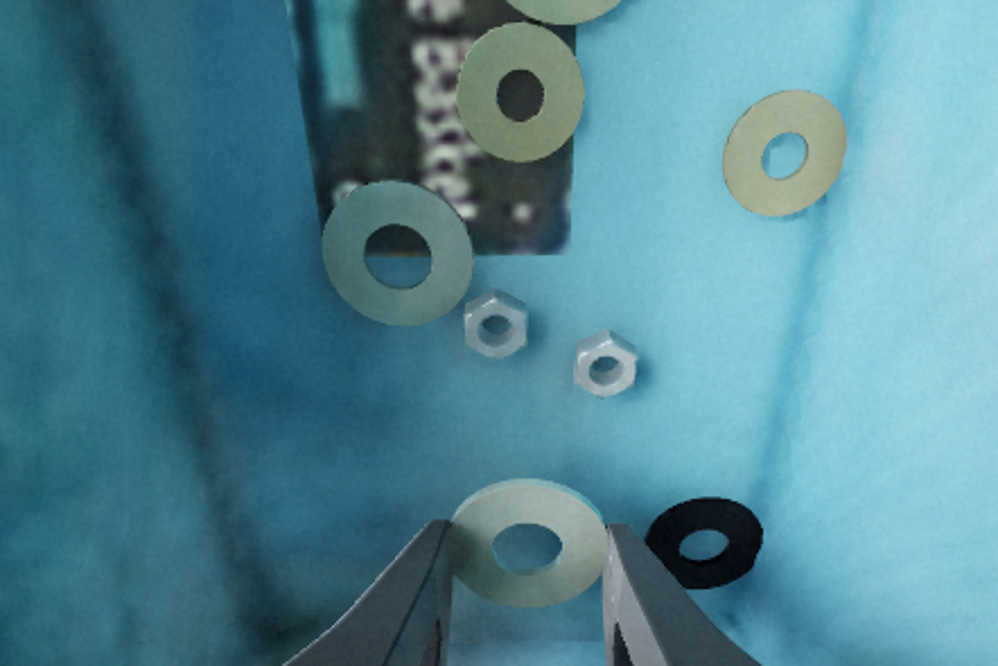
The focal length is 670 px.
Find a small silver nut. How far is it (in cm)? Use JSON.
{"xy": [518, 330], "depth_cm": 10.7}
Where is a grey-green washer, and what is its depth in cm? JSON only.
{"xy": [430, 208], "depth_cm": 10.0}
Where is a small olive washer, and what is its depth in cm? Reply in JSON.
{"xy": [515, 141], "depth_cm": 9.5}
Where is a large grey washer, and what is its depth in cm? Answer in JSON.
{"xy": [466, 531], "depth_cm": 10.2}
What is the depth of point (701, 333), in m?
0.113
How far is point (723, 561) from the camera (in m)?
0.138
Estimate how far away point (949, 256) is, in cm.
7.7
